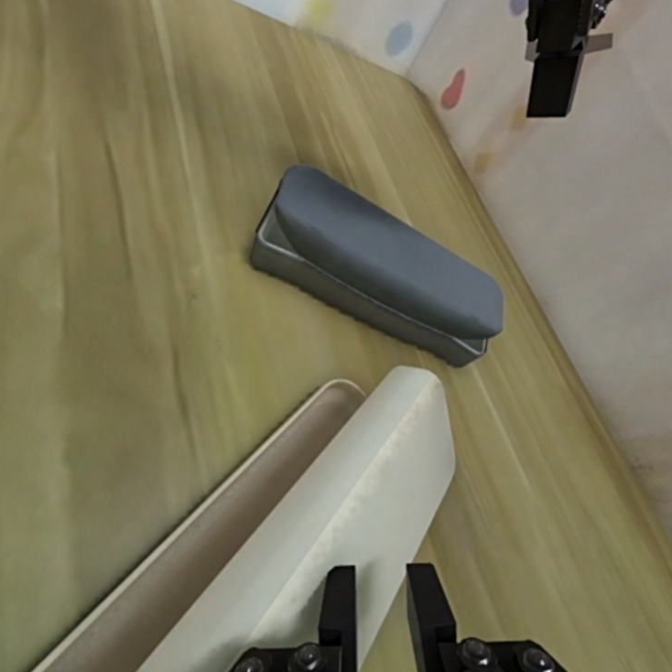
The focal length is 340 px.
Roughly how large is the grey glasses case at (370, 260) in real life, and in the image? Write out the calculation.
Physical span ≈ 15.7 cm
Edge pixels: (267, 208), (503, 327)
Apparent span = √((503 − 267)² + (327 − 208)²) = 264 px
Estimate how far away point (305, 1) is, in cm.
34.9
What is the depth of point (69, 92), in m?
0.192
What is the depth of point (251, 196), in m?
0.222
